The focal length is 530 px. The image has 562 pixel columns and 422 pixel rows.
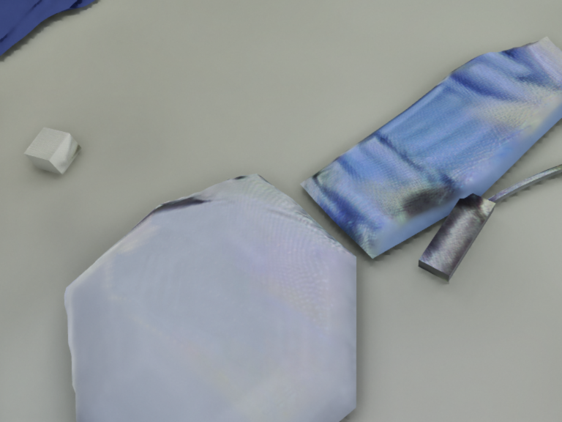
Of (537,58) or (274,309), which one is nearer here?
(274,309)

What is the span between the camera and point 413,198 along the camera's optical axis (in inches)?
13.92

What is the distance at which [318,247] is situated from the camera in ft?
1.06

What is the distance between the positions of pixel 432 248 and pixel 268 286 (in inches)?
4.35

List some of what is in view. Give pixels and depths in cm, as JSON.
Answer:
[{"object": "small white block", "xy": [58, 154], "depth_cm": 43.5}, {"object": "blue cloth", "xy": [356, 190], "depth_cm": 36.4}, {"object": "thin grey cable", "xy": [514, 188], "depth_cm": 35.7}]

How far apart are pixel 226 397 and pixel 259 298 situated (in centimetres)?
5.7

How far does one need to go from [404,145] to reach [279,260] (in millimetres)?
131

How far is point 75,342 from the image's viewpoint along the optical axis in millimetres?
328

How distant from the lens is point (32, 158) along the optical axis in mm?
439

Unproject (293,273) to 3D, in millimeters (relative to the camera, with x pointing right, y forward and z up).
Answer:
(7, 312, -37)

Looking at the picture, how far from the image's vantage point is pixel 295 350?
29.0 cm

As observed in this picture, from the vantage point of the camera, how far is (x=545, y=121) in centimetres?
37.1

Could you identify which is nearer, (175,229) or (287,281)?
(287,281)

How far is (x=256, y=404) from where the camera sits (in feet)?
0.92

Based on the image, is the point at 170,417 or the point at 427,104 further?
the point at 427,104

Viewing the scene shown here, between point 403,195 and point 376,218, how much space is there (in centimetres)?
2.6

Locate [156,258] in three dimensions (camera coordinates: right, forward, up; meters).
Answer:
(-0.078, 0.332, -0.030)

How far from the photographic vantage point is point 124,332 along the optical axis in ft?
1.02
